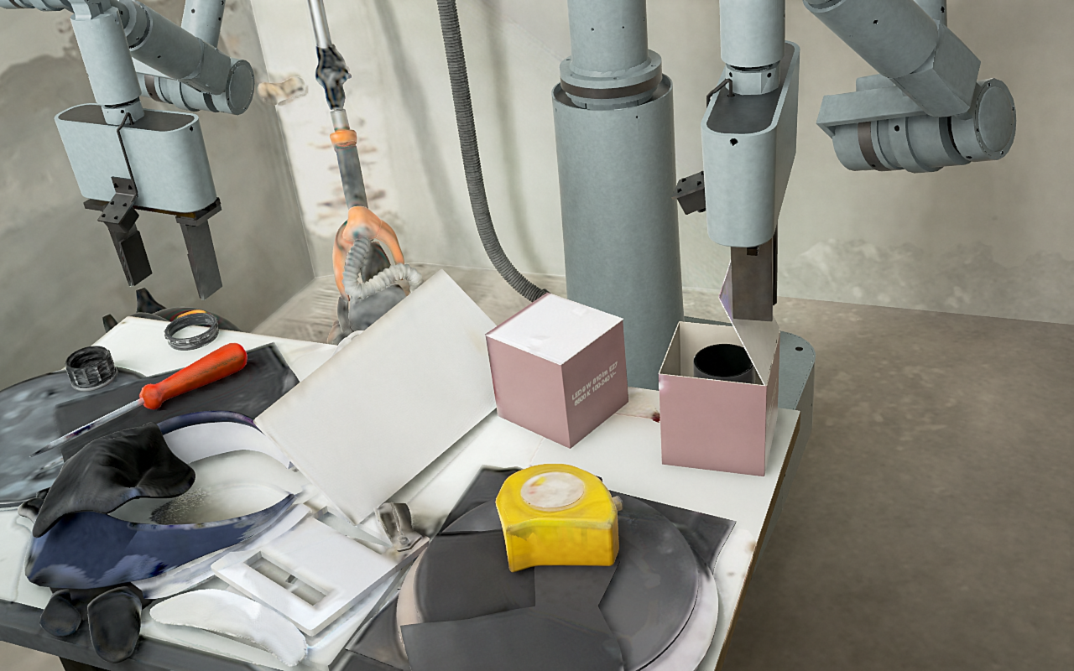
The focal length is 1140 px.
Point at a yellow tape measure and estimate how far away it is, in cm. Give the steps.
Pixel: (549, 528)
Edges: (500, 519), (617, 512)
Size in pixels = √((617 − 500)² + (519 − 512)²) = 117 px
Physical size ≈ 8.7 cm
Distance = focal length × physical size ÷ size in pixels = 1140 × 8.7 ÷ 117 = 84.8 cm
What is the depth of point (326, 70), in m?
2.387
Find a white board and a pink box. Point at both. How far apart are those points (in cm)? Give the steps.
White board: at (345, 428), depth ≈ 95.1 cm
Pink box: at (733, 429), depth ≈ 92.1 cm
Difference across the image ≈ 32.0 cm
Depth difference = 95.1 − 92.1 = 3.0 cm
Total distance = √(difference across the image² + depth difference²) = √(32.0² + 3.0²) = 32.1 cm
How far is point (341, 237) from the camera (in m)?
2.505
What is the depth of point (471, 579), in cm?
84.7
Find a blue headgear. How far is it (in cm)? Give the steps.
Pixel: (168, 555)
Edges: (24, 563), (269, 542)
Size in pixels = √((269 − 24)² + (563 − 542)²) = 246 px
Physical size ≈ 20.1 cm
Distance = focal length × physical size ÷ size in pixels = 1140 × 20.1 ÷ 246 = 93.1 cm
